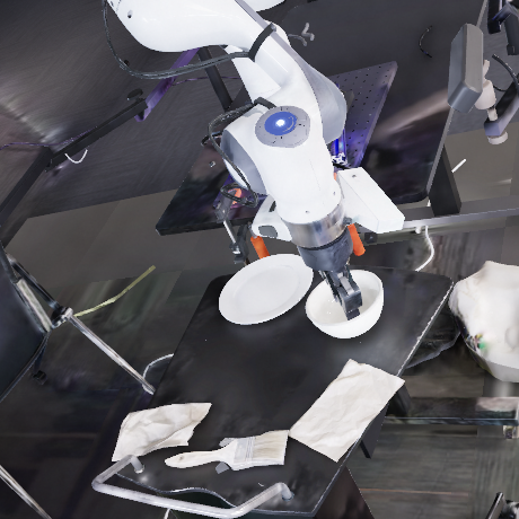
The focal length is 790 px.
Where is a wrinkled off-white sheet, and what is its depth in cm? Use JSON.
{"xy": [343, 416], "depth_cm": 117.6}
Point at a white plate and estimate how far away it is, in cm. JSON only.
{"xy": [278, 286], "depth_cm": 148.6}
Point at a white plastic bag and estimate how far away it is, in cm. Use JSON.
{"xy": [496, 308], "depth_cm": 206.8}
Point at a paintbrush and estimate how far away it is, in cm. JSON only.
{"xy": [269, 451], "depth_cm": 117.7}
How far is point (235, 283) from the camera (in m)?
1.539
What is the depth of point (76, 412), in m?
2.692
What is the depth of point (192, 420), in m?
1.304
